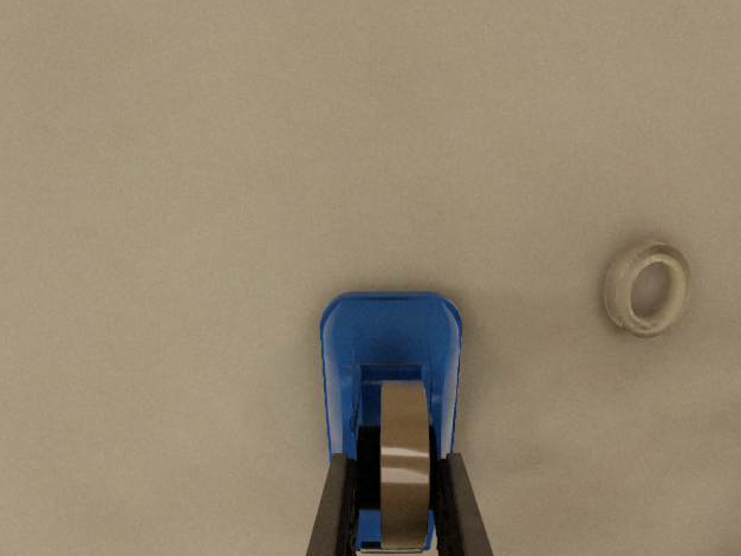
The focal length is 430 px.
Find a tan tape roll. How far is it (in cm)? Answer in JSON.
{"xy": [402, 399], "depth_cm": 11.2}
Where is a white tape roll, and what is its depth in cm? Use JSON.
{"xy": [676, 272], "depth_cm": 15.4}
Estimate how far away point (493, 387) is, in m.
0.179
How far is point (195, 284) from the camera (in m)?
0.166
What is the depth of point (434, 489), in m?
0.108
